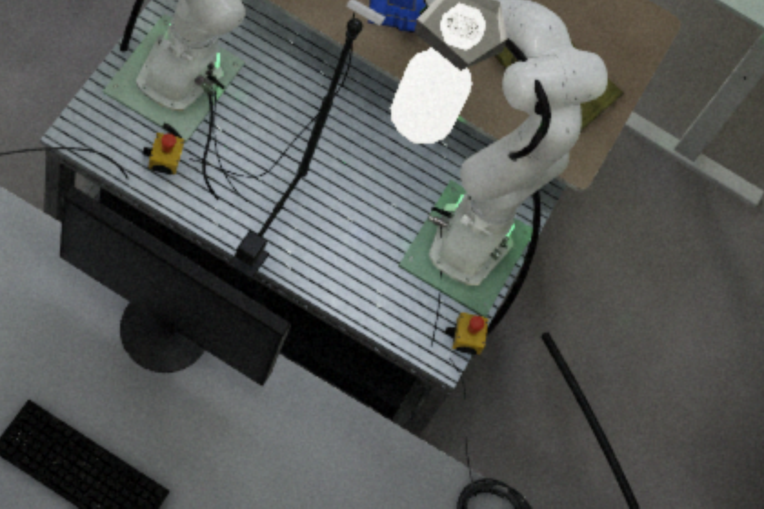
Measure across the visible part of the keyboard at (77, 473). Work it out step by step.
Actual size ≈ 13.1 cm
Endpoints: (62, 497), (97, 443)
Size in pixels = √((97 − 62)² + (497 − 443)²) = 64 px
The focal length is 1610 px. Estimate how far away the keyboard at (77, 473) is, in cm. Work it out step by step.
Depth = focal length × actual size / size in pixels = 1610 × 13.1 / 64 = 329.5 cm
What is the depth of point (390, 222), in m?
3.865
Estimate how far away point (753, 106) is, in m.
5.158
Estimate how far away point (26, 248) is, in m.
3.605
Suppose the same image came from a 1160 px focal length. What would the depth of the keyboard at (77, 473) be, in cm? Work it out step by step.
Depth = focal length × actual size / size in pixels = 1160 × 13.1 / 64 = 237.4 cm
